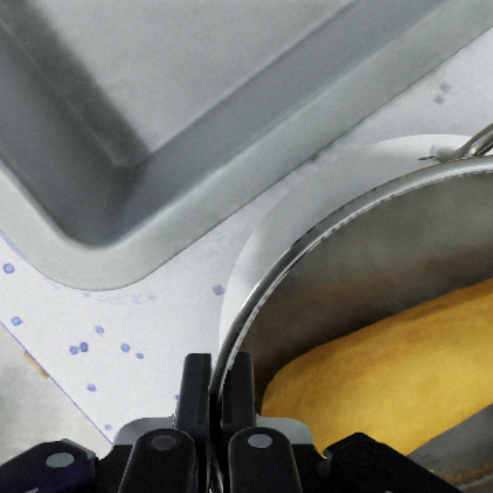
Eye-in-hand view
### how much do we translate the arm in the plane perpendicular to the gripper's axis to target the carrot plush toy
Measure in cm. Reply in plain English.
The planar move that aligns the end effector with the carrot plush toy is 6.6 cm to the right and 0.6 cm up.

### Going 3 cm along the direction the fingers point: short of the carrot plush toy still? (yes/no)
no

